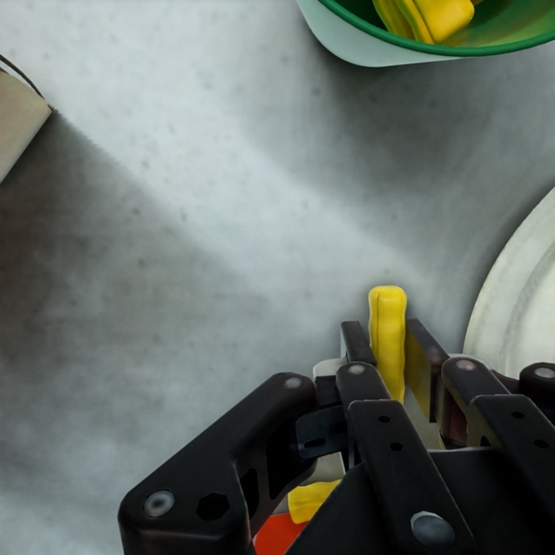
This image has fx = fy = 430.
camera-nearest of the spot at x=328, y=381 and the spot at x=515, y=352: the spot at x=328, y=381
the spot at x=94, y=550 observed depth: 19.9 centimetres
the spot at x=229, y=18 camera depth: 14.2 centimetres
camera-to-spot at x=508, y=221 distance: 15.8 centimetres
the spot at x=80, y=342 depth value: 17.3 centimetres
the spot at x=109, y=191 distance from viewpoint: 15.7 centimetres
